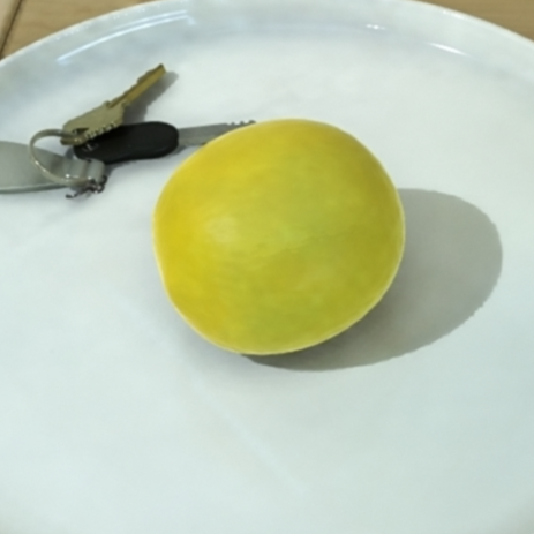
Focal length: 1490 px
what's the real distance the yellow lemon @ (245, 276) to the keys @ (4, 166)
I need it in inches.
approx. 5.4 in
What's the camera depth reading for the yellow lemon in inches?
approx. 15.8 in
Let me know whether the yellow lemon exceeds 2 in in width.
yes
